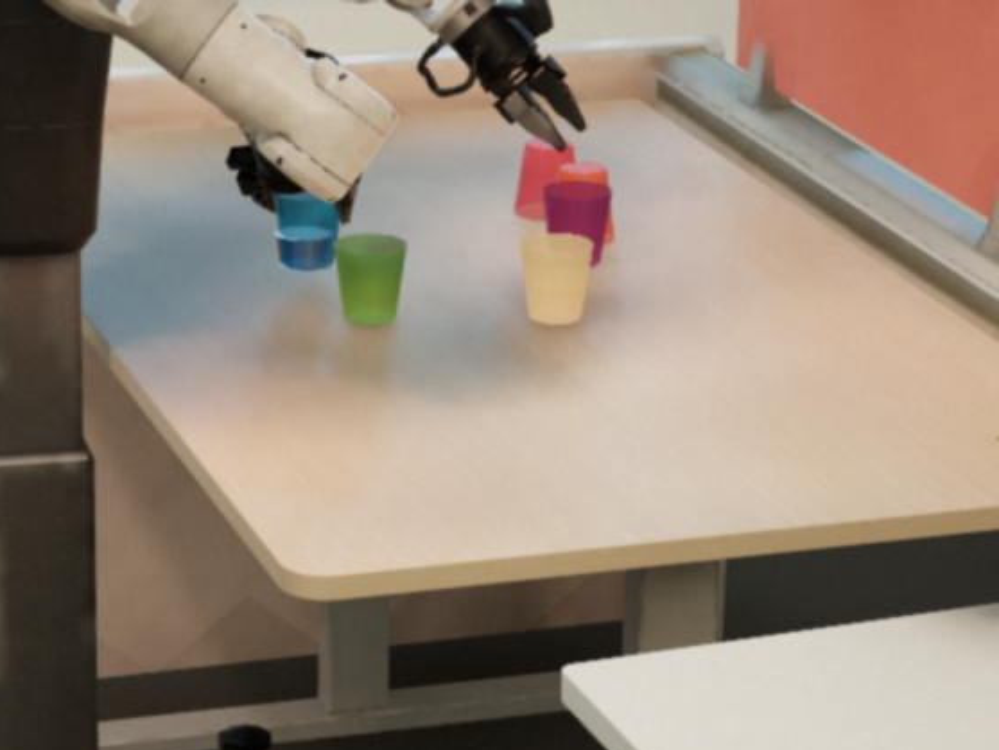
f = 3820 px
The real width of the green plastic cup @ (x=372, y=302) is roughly 0.07 m.
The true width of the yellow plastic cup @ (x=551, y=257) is 0.07 m.
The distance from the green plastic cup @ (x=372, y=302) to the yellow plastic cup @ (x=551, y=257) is 0.19 m.
